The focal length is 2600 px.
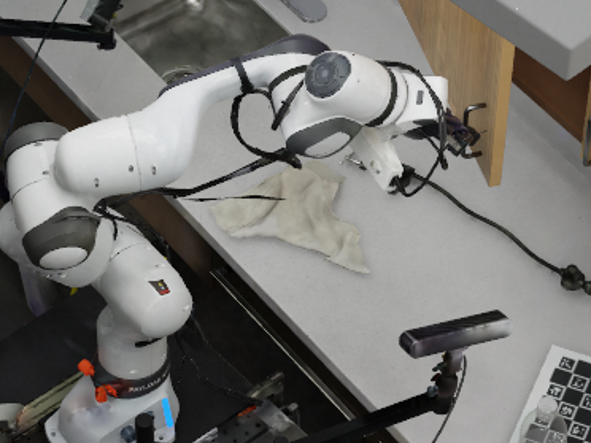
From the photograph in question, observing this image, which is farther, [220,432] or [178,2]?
[178,2]

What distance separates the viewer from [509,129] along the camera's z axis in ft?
15.373

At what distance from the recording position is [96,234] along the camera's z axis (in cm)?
369.5

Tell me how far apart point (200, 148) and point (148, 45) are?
46.2 cm

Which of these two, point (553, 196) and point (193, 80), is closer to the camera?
point (193, 80)

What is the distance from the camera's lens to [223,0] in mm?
5057

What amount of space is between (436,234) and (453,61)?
2.050ft

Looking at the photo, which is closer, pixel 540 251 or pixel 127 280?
pixel 127 280

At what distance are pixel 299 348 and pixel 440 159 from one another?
2.925 ft

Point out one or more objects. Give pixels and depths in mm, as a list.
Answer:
- faucet [309, 0]: 4890 mm
- cream cloth [302, 207]: 4493 mm
- black cable [572, 273]: 4396 mm

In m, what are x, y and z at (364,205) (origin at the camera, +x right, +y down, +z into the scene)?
(0.121, -0.028, 4.552)

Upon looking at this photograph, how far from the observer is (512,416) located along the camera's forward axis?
4.235m

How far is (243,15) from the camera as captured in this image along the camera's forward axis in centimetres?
500.8

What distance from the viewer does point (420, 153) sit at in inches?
182.74

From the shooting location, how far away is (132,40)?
504.5cm

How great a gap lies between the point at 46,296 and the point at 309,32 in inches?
35.45

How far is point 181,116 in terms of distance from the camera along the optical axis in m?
3.653

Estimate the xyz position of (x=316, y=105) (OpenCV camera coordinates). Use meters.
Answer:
(0.030, -0.161, 3.622)
